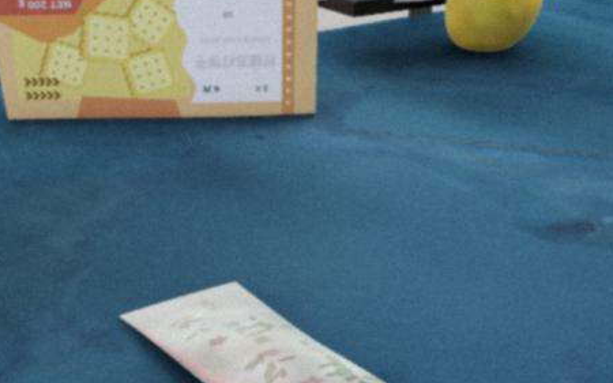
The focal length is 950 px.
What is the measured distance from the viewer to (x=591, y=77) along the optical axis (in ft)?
2.371

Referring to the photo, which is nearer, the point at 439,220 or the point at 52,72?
the point at 439,220

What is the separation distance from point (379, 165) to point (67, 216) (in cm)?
17.8

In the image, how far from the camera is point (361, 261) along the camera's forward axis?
434mm

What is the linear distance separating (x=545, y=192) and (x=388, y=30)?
38.7cm

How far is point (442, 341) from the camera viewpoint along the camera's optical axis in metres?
0.369

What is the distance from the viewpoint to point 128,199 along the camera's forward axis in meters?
0.500

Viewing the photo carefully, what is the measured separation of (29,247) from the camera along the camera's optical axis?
1.463 ft

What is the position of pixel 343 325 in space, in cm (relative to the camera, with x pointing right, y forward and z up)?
(1.5, 38.0, -5.4)

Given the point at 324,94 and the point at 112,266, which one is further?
the point at 324,94

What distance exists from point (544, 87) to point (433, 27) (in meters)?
0.203

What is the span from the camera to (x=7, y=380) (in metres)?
0.342

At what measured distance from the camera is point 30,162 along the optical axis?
21.66 inches

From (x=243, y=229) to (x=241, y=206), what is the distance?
0.029 m

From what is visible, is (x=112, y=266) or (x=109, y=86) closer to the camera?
(x=112, y=266)

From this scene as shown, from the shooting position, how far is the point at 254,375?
31.2cm

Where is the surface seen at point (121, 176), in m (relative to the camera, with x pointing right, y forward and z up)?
(-0.103, 0.531, 0.008)
